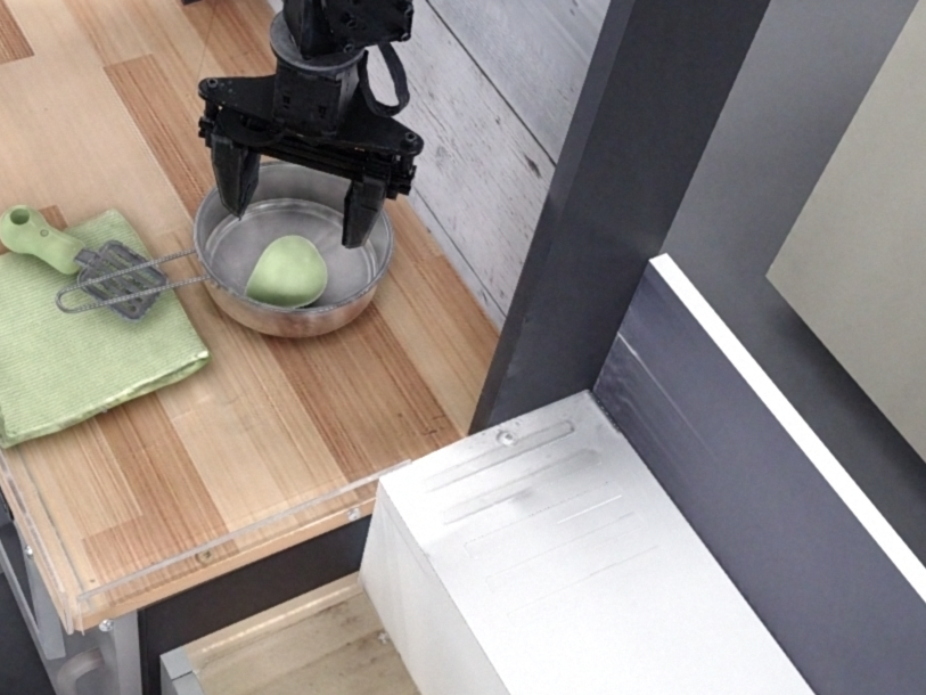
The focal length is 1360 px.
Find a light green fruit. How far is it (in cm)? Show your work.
Pixel: (295, 270)
Edge pixels: (259, 259), (323, 291)
Span in the image = sqrt((323 - 259)**2 + (291 - 259)**2) = 72 px
Actual span ~ 3.4 cm
Distance from the camera = focal length * actual span / span in the image = 1360 * 3.4 / 72 = 64.2 cm
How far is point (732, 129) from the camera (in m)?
1.539
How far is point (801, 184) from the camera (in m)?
1.498
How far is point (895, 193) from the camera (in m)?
1.167
